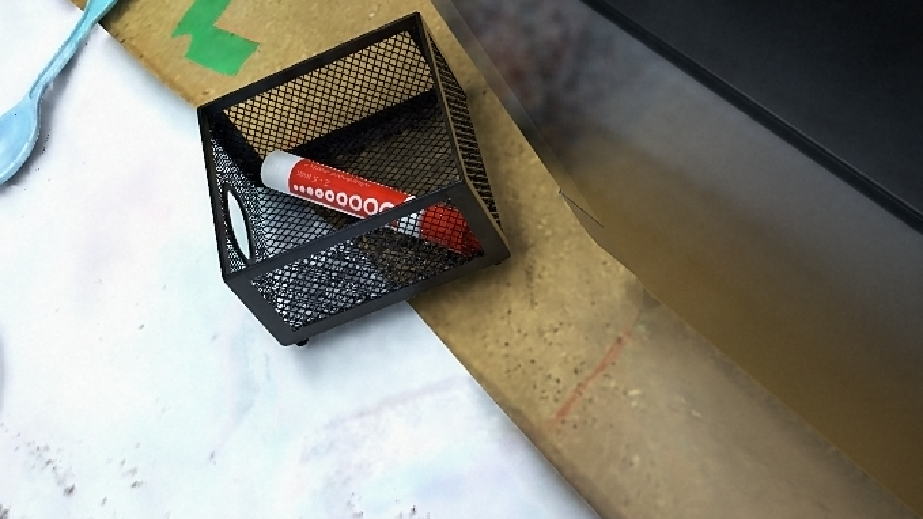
width (the black mesh basket) (cm) ... 12
